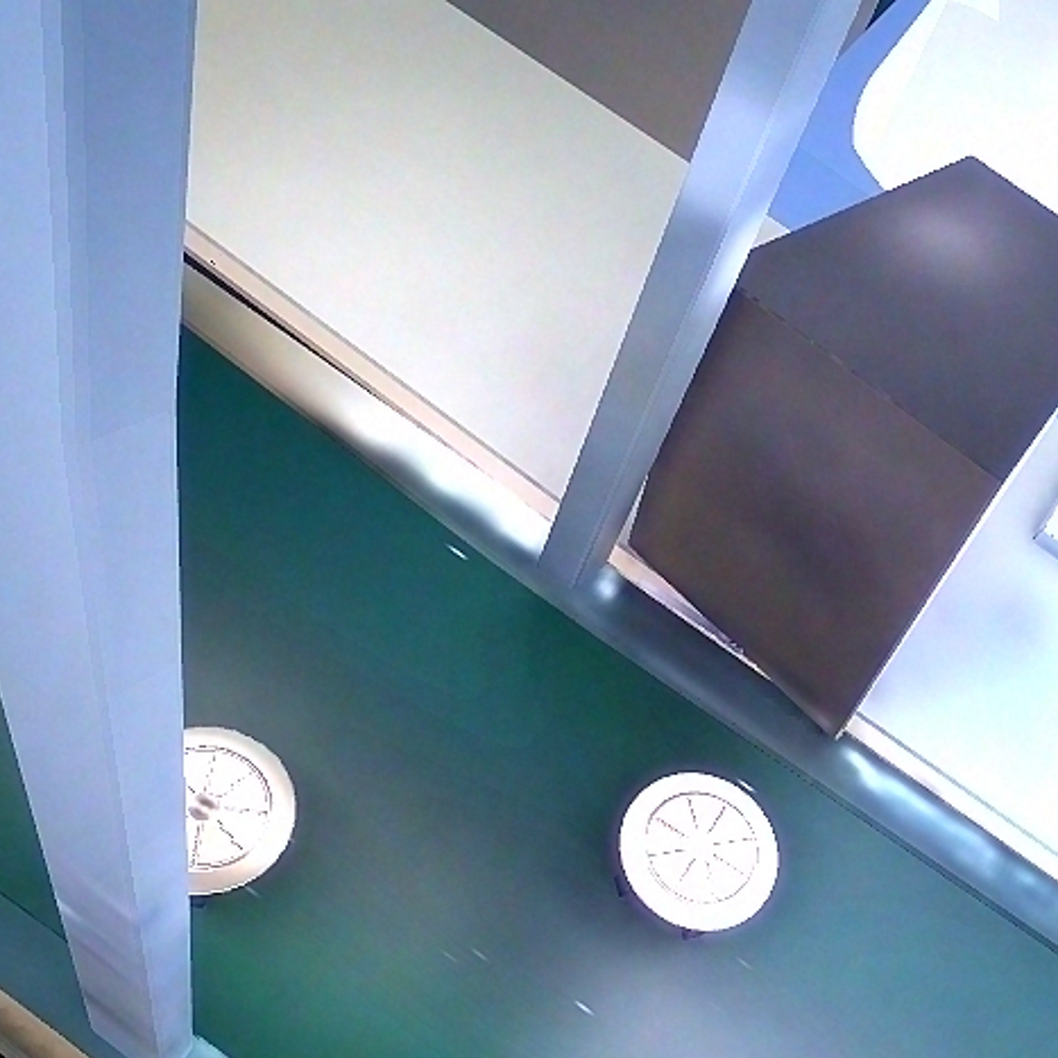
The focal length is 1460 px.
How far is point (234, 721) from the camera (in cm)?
97.2
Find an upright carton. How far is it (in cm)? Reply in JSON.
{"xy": [864, 422], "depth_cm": 85.8}
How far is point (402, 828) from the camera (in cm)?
97.1
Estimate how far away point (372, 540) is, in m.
1.063
